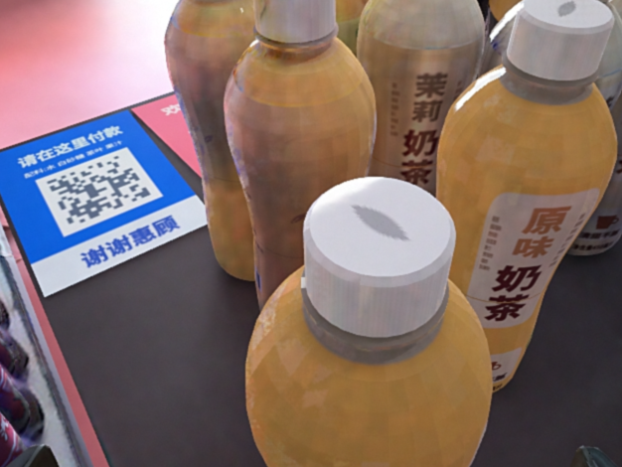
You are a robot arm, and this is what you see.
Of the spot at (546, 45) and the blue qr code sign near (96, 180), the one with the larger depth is the blue qr code sign near (96, 180).
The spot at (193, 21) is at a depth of 24.8 cm.
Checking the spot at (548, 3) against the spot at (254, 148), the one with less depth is the spot at (548, 3).
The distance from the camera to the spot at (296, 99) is 20.5 cm.
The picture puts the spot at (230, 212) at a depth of 32.4 cm.
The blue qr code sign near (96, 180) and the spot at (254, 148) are 27.9 cm apart.
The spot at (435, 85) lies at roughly 26.7 cm from the camera.
